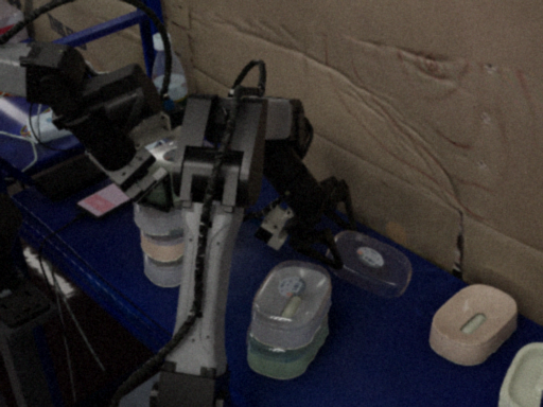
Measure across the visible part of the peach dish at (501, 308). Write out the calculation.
Real size ≈ 9.6 cm
Edge pixels: (449, 299), (497, 347)
Apparent size = √((497 − 449)² + (347 − 299)²) = 68 px
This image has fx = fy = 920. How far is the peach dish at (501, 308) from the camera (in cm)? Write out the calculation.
Distance from the camera = focal length × real size ÷ apparent size = 920 × 9.6 ÷ 68 = 129.9 cm
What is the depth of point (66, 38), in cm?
165.5
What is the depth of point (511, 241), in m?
1.306
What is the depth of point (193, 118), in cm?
106.6
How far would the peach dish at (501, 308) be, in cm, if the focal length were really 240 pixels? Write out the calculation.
Distance from the camera = focal length × real size ÷ apparent size = 240 × 9.6 ÷ 68 = 33.9 cm
